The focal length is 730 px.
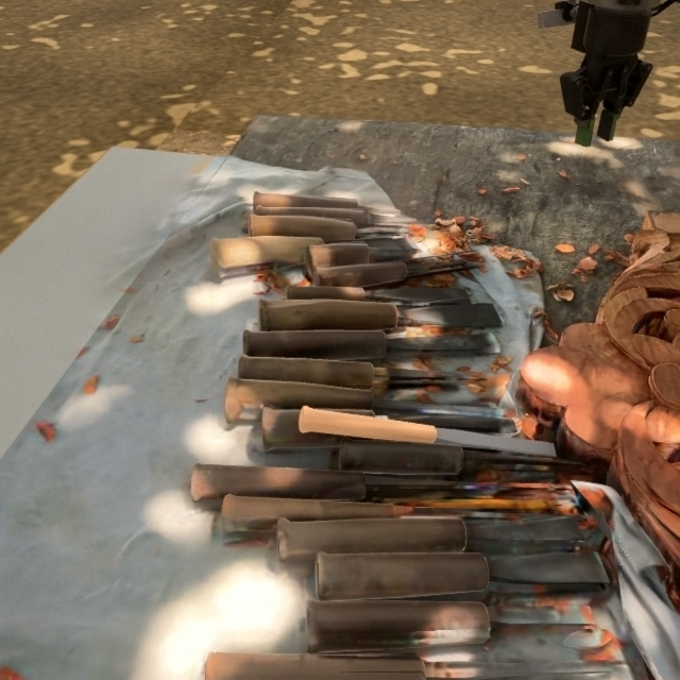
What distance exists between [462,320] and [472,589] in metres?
0.324

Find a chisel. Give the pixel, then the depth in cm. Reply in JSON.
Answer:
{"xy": [316, 423], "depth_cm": 59.3}

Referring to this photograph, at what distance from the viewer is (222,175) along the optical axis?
105.1 centimetres

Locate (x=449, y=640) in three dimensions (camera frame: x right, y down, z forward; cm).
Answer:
(7.4, 20.1, 48.7)

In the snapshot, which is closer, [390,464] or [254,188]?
[390,464]

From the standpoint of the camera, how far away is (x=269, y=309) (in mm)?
732

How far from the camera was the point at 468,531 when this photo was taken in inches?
21.72

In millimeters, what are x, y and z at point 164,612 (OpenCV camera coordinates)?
(-125, 194, 518)

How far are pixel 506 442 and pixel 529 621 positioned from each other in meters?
0.171

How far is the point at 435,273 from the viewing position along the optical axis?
2.818 feet

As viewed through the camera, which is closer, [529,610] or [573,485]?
[529,610]

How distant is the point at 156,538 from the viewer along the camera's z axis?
56.7 centimetres

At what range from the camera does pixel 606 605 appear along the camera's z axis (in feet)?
1.725

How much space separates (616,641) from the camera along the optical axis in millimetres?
504

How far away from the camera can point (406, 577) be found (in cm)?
51.0

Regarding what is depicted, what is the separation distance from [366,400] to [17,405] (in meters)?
0.327

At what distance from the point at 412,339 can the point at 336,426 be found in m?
0.179

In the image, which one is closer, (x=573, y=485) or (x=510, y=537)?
(x=510, y=537)
